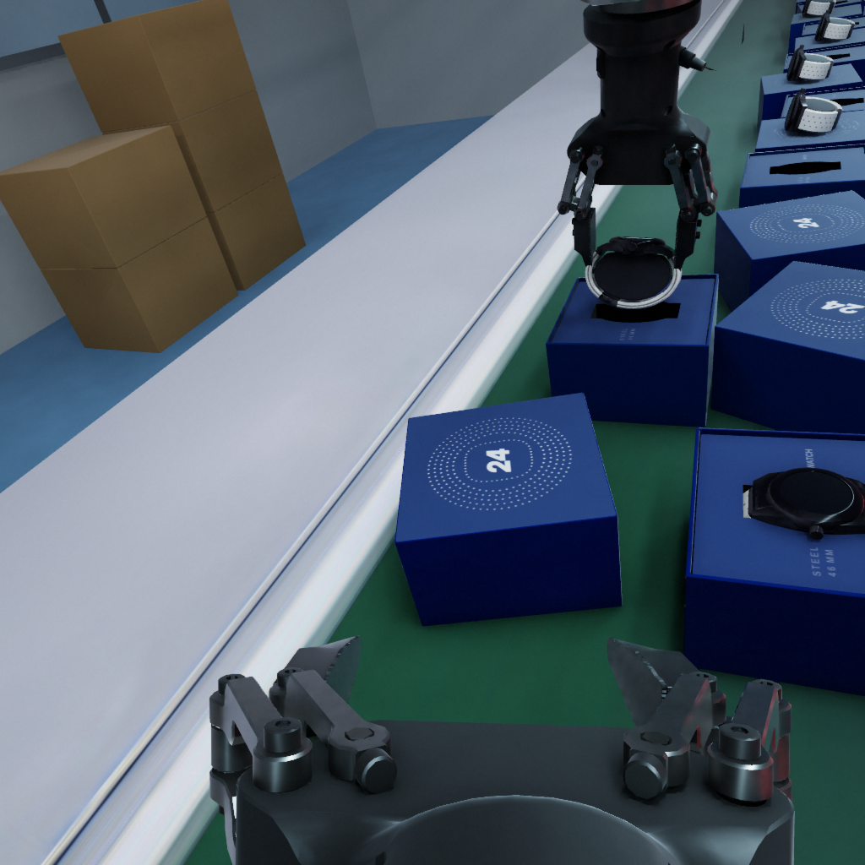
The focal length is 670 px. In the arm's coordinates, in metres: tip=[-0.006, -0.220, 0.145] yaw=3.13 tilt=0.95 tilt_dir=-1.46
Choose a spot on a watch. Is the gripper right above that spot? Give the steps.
Watch: pixel (652, 274)
Where the gripper would land: (531, 837)
Gap right in the picture ≈ 0.142 m
Gap up in the picture ≈ 0.358 m
Picture right, in the arm's axes = (cos(yaw), sin(yaw)) = (cos(3.13), sin(3.13)) = (-1.000, 0.012)
Picture up, in the arm's axes = (-sin(yaw), cos(yaw)) = (-0.012, -1.000)
Move = gap right · picture right + gap up · picture up = 0.142 · (-1.000, 0.012) + 0.358 · (-0.012, -1.000) = (-0.146, -0.356) m
Goal = tip + move = (-0.006, -0.220) + (-0.146, -0.356) = (-0.152, -0.576) m
Distance to move = √((-0.146)² + (-0.356)²) = 0.385 m
Lined up (within 0.02 m)? 0.385 ≥ 0.02, so no
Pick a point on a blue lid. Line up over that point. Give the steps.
Blue lid: pixel (464, 555)
Where the gripper would land: (531, 837)
Gap right in the picture ≈ -0.019 m
Gap up in the picture ≈ 0.127 m
Picture right, in the arm's axes = (cos(yaw), sin(yaw)) = (cos(3.13), sin(3.13)) = (-1.000, 0.012)
Picture up, in the arm's axes = (-sin(yaw), cos(yaw)) = (-0.012, -1.000)
Move = gap right · picture right + gap up · picture up = -0.019 · (-1.000, 0.012) + 0.127 · (-0.012, -1.000) = (0.017, -0.127) m
Goal = tip + move = (-0.006, -0.220) + (0.017, -0.127) = (0.011, -0.347) m
Distance to move = √(0.017² + (-0.127)²) = 0.128 m
Lined up before the move (within 0.02 m)? 0.128 ≥ 0.02, so no
